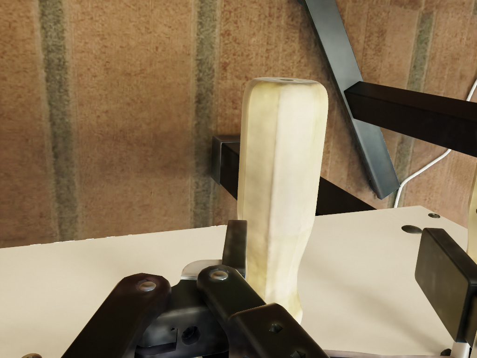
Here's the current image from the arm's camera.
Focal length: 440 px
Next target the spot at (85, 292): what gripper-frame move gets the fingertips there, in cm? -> Left by 16.3 centimeters / down by 12.5 centimeters / forward by 14.8 centimeters.
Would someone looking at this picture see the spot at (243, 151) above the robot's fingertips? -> Yes.
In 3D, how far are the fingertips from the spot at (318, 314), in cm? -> About 19.4 centimeters.
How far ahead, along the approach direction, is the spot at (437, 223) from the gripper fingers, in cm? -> About 34.2 centimeters.
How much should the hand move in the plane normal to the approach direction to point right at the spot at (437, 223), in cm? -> Right by 19.3 centimeters / down by 14.7 centimeters.
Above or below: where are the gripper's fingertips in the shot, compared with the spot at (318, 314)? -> Above.
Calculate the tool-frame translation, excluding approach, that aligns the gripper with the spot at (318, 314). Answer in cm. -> Right by 2.3 centimeters / down by 13.4 centimeters.
